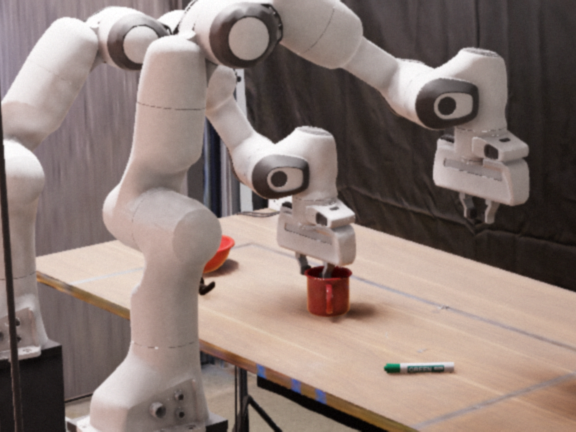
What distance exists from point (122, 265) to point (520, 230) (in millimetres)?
835

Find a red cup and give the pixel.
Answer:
(325, 290)

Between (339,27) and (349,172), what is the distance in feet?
4.135

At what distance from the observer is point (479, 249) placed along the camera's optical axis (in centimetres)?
409.9

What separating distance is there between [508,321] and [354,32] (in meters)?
0.817

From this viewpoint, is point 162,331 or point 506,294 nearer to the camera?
point 162,331

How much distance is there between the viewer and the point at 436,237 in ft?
13.773

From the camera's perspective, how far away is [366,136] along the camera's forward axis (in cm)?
430.5

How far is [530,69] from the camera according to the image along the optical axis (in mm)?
3900

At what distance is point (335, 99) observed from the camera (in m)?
4.361

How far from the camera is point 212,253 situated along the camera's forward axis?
3.072 meters

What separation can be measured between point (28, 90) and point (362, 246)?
1020 mm

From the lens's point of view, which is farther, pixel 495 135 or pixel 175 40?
pixel 495 135

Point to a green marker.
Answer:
[420, 366]

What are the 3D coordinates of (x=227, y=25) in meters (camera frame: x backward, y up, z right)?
(-3.016, 0.294, -0.093)

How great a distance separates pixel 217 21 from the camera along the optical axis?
303.0 cm

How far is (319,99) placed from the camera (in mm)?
4401

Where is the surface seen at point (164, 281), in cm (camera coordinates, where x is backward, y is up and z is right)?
(-310.0, -10.4, -19.6)
